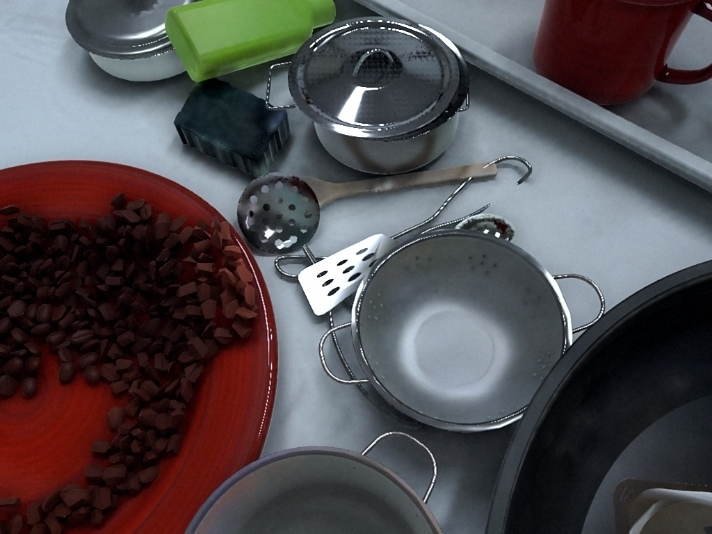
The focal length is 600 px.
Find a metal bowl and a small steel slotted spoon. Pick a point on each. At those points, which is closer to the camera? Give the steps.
Metal bowl: pixel (428, 354), depth: about 29.4 cm
Small steel slotted spoon: pixel (271, 181), depth: about 33.7 cm
Depths: 29.4 < 33.7
Closer to the camera: metal bowl
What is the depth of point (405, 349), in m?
0.295
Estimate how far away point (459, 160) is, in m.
0.361
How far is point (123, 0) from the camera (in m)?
0.390
